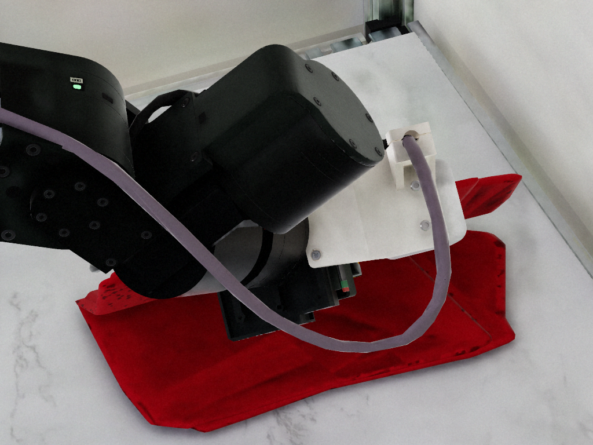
In this photo, of point column 278, row 25 and point column 579, row 405, the one closer to the camera is point column 579, row 405.
Point column 560, row 154 appears at a camera distance of 46 inches.
Relative to the camera, point column 290, row 66 sits at a depth of 32 inches.
Point column 560, row 154 and point column 60, row 157 sit about 18 inches from each other.
The camera depth at point column 60, row 157 is 31 inches.
The camera depth at point column 407, row 72 is 50 inches.
From where the picture was taken, point column 396, row 81 is about 50 inches away.
The distance of point column 290, row 66 from point column 407, row 72 is about 19 inches.
